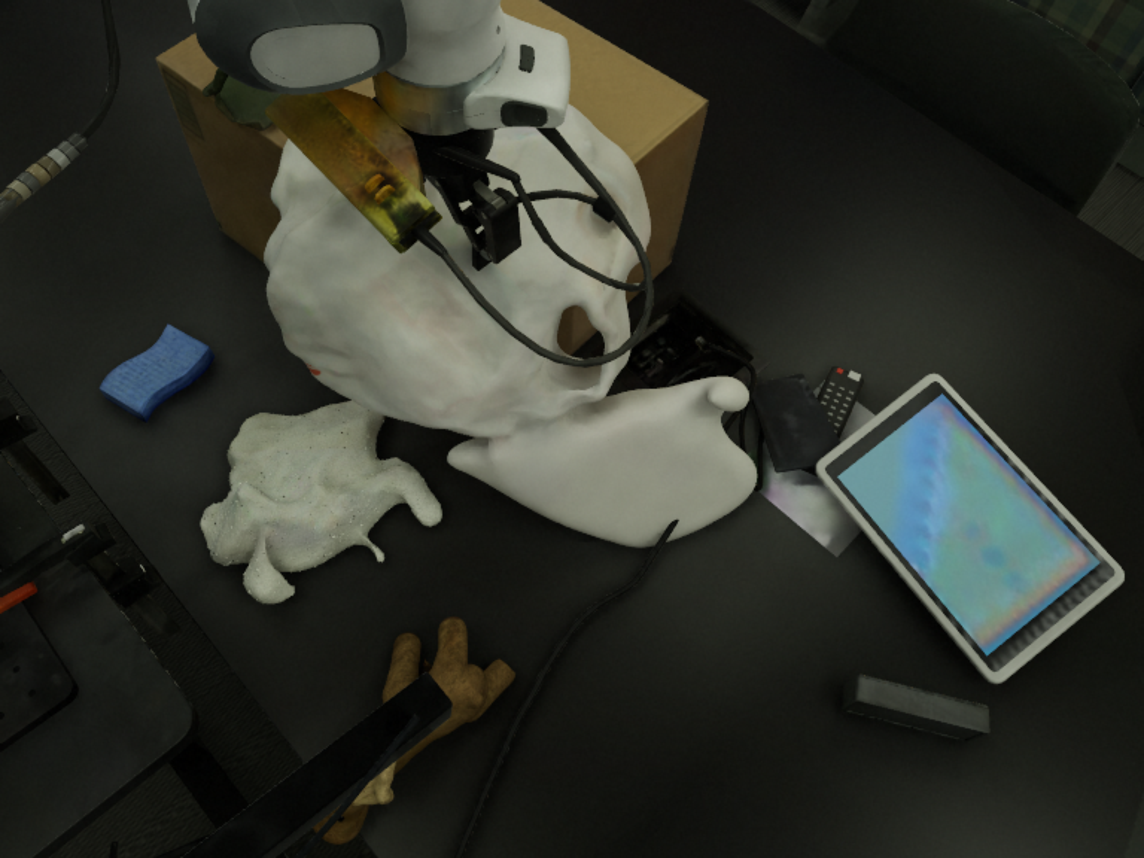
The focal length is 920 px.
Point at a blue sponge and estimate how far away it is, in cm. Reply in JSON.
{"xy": [188, 364], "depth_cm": 104.9}
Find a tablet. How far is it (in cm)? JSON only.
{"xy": [927, 487], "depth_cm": 98.9}
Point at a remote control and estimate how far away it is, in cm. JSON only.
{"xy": [840, 389], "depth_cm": 110.3}
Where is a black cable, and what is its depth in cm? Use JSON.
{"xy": [590, 611], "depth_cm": 93.5}
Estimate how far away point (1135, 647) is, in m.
0.979
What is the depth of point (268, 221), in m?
1.051
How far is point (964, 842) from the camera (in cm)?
86.7
